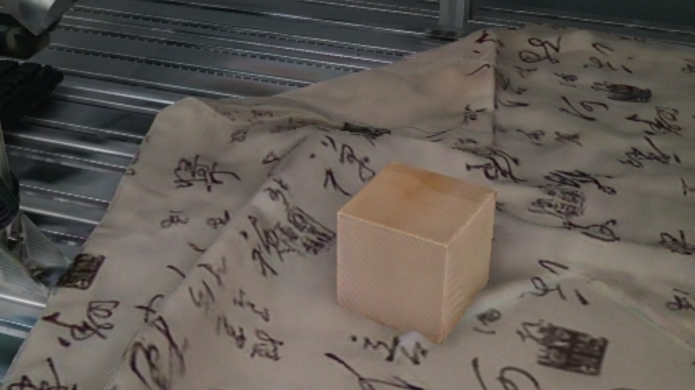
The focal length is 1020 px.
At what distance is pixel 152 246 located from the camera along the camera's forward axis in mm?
572

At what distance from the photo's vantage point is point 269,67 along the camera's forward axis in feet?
2.59

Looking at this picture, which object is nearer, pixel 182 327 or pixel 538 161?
pixel 182 327

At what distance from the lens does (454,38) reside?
84.3 centimetres

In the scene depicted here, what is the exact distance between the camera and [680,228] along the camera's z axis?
1.944ft

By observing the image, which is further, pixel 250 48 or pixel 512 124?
pixel 250 48

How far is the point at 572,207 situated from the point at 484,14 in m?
0.33

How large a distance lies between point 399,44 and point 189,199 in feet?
0.93

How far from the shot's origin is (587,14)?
88.8 centimetres

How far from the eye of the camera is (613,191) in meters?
0.62

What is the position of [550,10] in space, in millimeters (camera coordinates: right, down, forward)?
(178, -162, 896)

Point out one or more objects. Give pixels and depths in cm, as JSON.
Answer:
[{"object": "light wooden block", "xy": [392, 235], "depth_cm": 48.2}]

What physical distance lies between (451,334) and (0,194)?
0.24 meters

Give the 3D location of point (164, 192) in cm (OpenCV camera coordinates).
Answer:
(-11.2, -0.1, 62.1)

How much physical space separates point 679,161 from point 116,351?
37.8cm

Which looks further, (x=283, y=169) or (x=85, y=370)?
(x=283, y=169)

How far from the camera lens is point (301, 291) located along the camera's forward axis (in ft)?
1.76

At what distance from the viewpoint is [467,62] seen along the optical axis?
2.457ft
